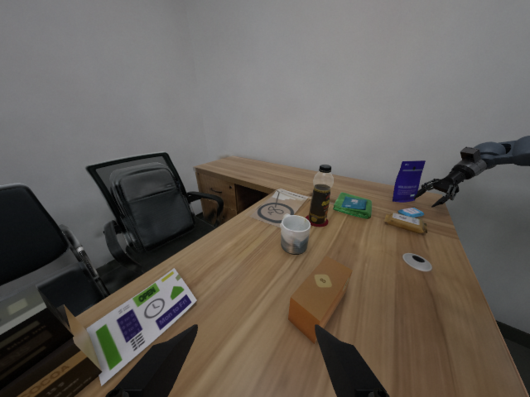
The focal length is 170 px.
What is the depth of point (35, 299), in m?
0.24
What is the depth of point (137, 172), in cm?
97.9
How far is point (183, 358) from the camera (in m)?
0.10
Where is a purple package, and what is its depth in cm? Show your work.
Position in the image: (412, 173)
Opposite edges: (402, 202), (413, 161)
Apparent size = √((413 - 402)² + (202 - 161)²) = 42 px
True size ≈ 20.0 cm
Depth = focal length × true size / apparent size = 170 × 20.0 / 42 = 81.0 cm
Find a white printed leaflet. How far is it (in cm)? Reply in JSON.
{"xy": [116, 331], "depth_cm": 36.0}
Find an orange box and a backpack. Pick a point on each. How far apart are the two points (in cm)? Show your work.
Orange box: pixel (304, 309), depth ≈ 32.8 cm
Backpack: pixel (141, 193), depth ≈ 98.3 cm
Difference across the image ≈ 80.7 cm
Depth difference = 98.3 - 32.8 = 65.5 cm
Straight-line distance = √(difference across the image² + depth difference²) = √(80.7² + 65.5²) = 103.9 cm
